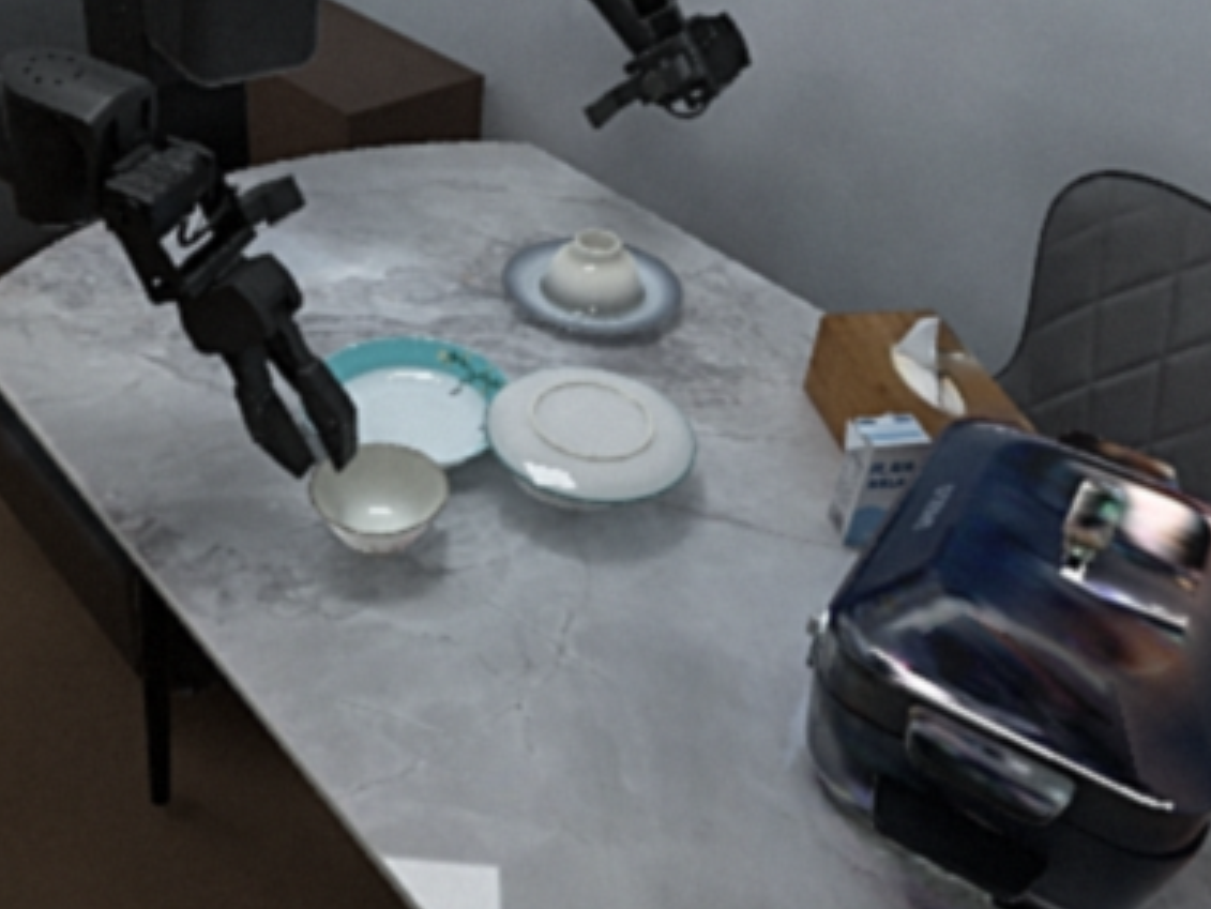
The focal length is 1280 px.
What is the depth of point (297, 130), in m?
2.34
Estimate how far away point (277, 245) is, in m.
1.49
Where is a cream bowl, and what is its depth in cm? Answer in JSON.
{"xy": [406, 499], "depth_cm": 109.8}
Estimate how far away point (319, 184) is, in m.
1.62
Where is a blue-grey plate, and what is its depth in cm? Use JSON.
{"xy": [660, 309], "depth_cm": 139.3}
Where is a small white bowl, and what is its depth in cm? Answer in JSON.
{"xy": [602, 277], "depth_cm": 137.6}
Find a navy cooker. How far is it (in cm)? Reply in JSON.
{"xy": [968, 573], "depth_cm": 83.2}
